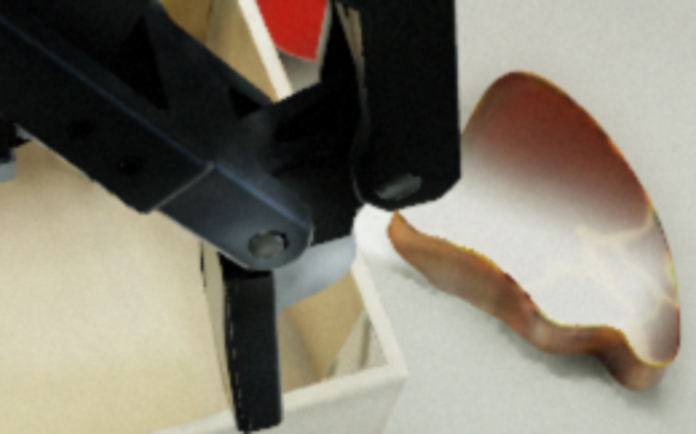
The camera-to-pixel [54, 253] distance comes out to 18.4 inches.
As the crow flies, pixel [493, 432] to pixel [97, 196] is 4.8 inches.
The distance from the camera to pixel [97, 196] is 18.8 inches.
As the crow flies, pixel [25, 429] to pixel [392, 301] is 4.1 inches.
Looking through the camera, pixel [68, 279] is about 18.3 inches away.
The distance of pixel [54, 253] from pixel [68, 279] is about 0.3 inches.
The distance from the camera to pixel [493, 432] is 18.4 inches.
